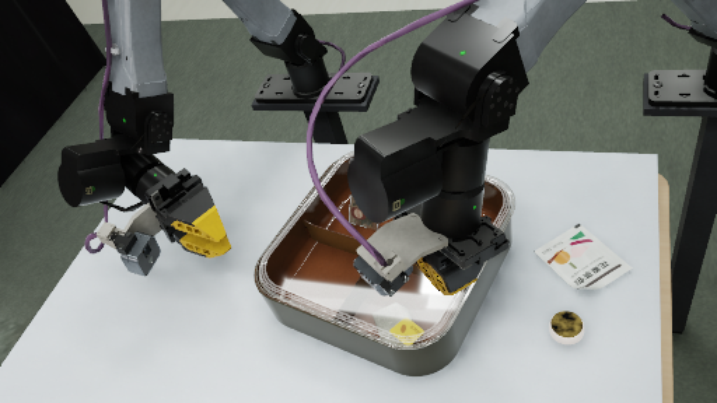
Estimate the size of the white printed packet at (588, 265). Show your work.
Actual size ≈ 8.5 cm
Edge pixels: (554, 237), (609, 283)
Apparent size = √((609 − 554)² + (283 − 237)²) = 72 px
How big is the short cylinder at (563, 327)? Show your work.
Actual size ≈ 3.6 cm
Edge pixels: (548, 327), (583, 327)
Apparent size = 583 − 548 = 35 px
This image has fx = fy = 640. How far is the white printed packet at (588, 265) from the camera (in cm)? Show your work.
Depth = focal length × actual size / apparent size = 640 × 8.5 / 72 = 75.6 cm
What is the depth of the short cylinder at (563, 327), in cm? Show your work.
Depth = focal length × actual size / apparent size = 640 × 3.6 / 35 = 65.8 cm
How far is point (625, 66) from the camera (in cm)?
186.0
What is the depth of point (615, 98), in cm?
177.8
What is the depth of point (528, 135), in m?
1.757
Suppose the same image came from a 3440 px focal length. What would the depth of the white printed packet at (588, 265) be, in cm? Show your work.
Depth = focal length × actual size / apparent size = 3440 × 8.5 / 72 = 406.1 cm
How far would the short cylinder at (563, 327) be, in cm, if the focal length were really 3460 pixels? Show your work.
Depth = focal length × actual size / apparent size = 3460 × 3.6 / 35 = 355.9 cm
